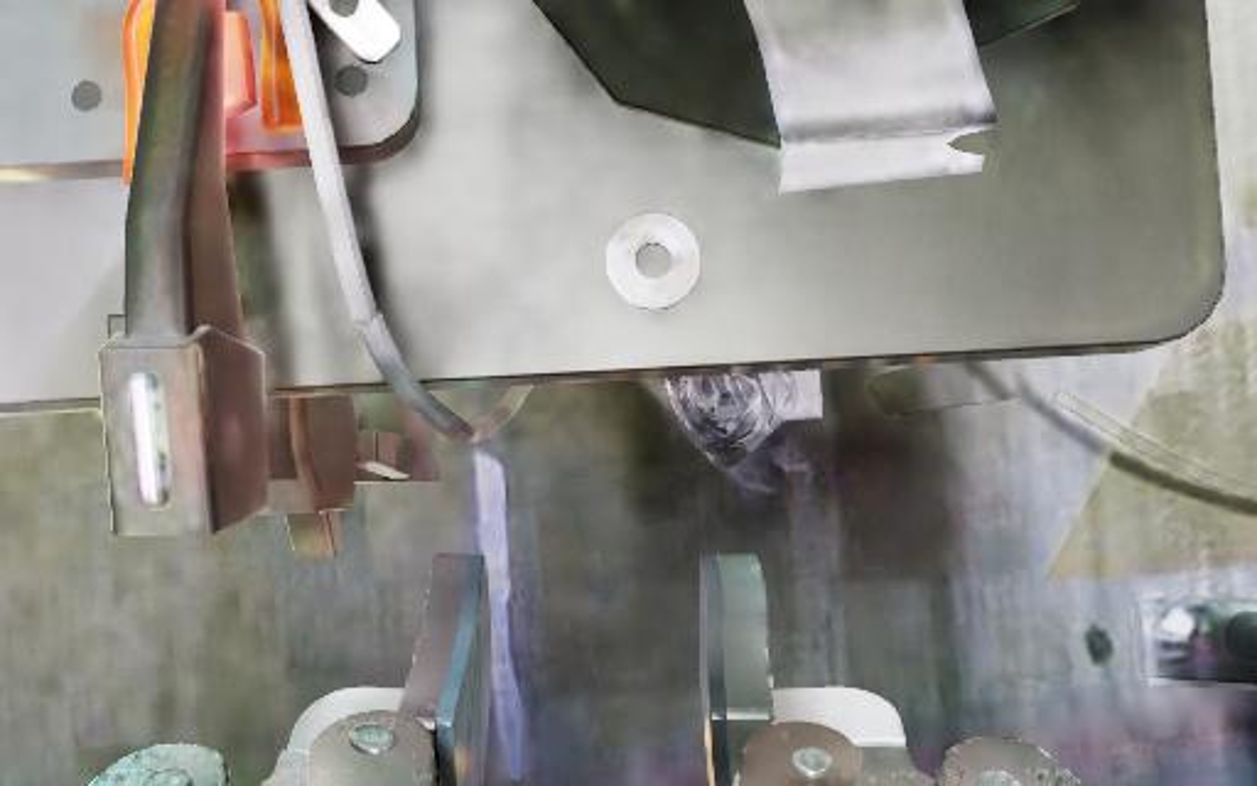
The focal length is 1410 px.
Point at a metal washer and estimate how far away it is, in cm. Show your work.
Location: (671, 239)
Edges: (619, 226), (687, 294)
Apparent size = sqrt((687 - 619)^2 + (294 - 226)^2) = 96 px
True size ≈ 1.9 cm
Depth = focal length * true size / apparent size = 1410 * 1.9 / 96 = 27.9 cm
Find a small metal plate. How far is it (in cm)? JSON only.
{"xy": [379, 38], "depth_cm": 26.3}
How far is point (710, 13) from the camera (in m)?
0.272
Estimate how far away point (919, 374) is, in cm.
103.3
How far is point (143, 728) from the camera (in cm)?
111.9
